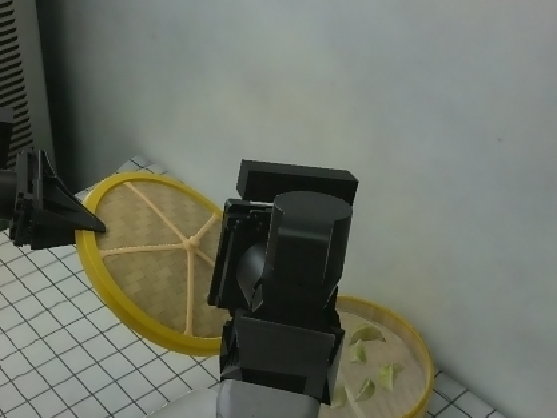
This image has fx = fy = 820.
Estimate the true distance between the spot at x=44, y=305 and the spot at x=274, y=168. I need it in meters. Roughly is fine.
Somewhere around 0.75 m.

Estimate the distance that separates the spot at x=329, y=382 and the spot at x=110, y=365. I need it in meters. Roughly is fine.
About 0.71 m, straight-line.

What is the distance between the camera and the spot at x=110, y=365, in meters? Roughly is fine.
I'd say 1.19 m.

What's the camera depth reading for the spot at x=247, y=246, in meters? Roughly is fine.
0.69 m from the camera.

